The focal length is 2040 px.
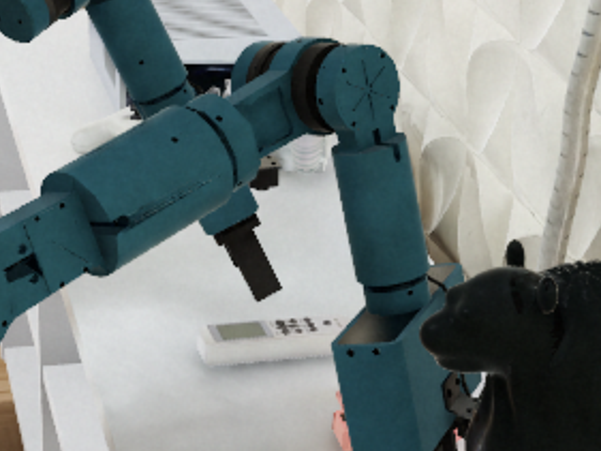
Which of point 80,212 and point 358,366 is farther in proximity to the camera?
point 358,366

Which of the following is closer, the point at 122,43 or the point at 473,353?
the point at 473,353

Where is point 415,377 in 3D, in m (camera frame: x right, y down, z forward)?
(0.071, 0.094, 1.254)

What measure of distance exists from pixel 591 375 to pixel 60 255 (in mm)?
307

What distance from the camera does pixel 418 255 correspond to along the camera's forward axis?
1274mm

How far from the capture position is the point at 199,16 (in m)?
2.368

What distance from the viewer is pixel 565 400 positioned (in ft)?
3.523

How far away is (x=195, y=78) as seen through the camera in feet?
7.277

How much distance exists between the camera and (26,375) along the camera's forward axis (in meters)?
2.770

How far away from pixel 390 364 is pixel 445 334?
0.536 feet

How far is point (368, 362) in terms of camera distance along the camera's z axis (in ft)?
4.068

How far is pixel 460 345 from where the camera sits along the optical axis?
3.528 ft

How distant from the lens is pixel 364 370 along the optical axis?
124.3 cm

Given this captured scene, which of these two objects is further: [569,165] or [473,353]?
[569,165]

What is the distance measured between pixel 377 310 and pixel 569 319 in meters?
0.235

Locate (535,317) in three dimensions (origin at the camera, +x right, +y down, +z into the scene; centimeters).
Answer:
(12.4, 4.8, 106.9)

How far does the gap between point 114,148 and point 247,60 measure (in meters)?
0.154

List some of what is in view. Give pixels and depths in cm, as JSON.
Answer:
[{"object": "white remote control", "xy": [291, 345], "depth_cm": 168.2}, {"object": "black statue", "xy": [557, 360], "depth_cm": 106.9}]
